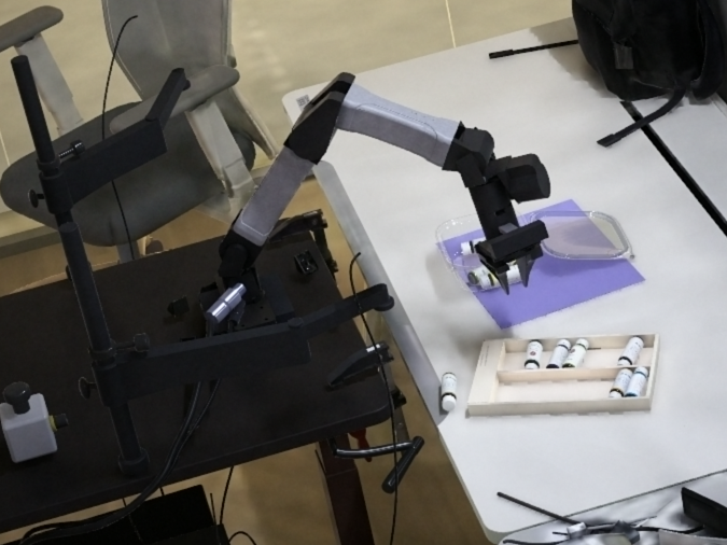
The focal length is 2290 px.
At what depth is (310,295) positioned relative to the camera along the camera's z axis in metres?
3.88

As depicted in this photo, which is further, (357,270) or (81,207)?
(357,270)

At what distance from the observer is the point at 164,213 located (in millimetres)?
4988

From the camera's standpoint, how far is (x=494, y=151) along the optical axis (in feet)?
14.05

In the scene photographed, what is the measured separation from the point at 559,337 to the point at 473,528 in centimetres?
93.9

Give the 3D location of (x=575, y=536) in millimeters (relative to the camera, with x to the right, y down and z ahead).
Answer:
(300, 374, 3239)

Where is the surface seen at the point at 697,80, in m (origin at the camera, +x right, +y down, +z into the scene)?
(0.622, -0.358, 4.260)

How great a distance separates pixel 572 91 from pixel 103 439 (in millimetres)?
1315

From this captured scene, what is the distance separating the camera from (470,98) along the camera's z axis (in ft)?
14.72

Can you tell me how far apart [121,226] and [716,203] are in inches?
58.68

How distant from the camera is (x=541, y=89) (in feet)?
14.64

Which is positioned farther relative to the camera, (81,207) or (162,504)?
(81,207)

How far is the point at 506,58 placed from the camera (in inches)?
181.45

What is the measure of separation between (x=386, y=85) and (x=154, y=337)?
3.208 ft

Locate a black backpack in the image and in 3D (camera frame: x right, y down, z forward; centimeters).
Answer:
(625, 9), at (48.4, -48.7, 423.0)

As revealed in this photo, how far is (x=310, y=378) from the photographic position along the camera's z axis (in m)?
3.65

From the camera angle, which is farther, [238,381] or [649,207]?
[649,207]

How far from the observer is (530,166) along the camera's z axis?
3.52 m
